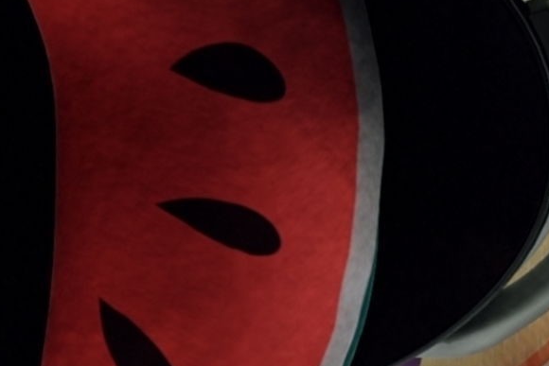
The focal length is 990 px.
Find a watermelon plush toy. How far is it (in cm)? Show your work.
Position in the image: (184, 261)
Opposite edges: (55, 214), (380, 186)
Apparent size = √((380 − 55)² + (214 − 186)²) = 326 px
True size ≈ 4.5 cm
Depth = focal length × true size / apparent size = 990 × 4.5 / 326 = 13.7 cm
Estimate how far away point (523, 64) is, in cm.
11.9
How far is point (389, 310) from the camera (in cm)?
15.9
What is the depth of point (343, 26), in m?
0.137
